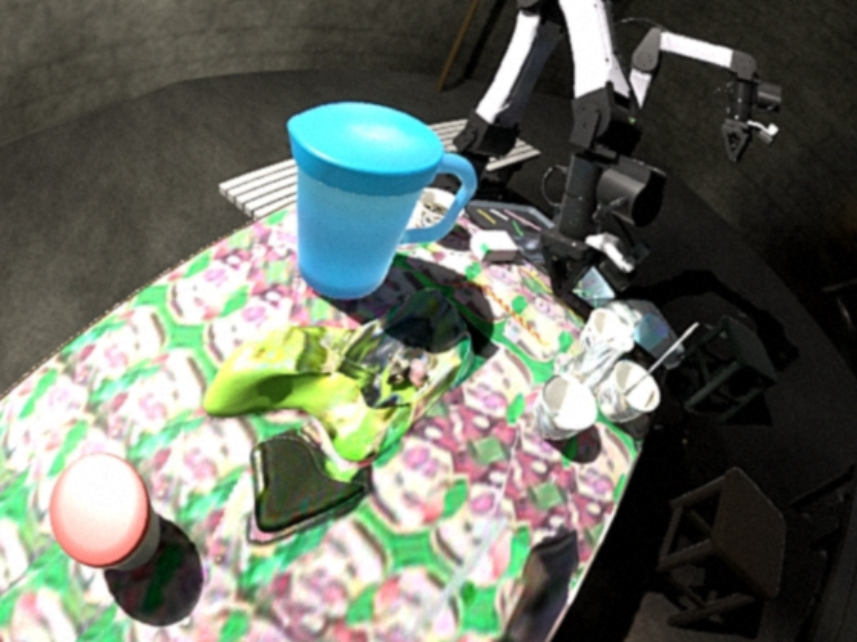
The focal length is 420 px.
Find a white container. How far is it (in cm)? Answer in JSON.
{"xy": [577, 405], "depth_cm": 46.9}
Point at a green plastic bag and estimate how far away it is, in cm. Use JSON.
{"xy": [371, 366], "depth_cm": 43.4}
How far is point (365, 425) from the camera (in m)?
0.39
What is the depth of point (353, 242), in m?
0.39
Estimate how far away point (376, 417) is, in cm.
39.4
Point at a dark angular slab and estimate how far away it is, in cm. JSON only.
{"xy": [282, 492], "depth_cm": 33.6}
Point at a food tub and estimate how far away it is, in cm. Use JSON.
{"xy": [115, 494], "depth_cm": 22.2}
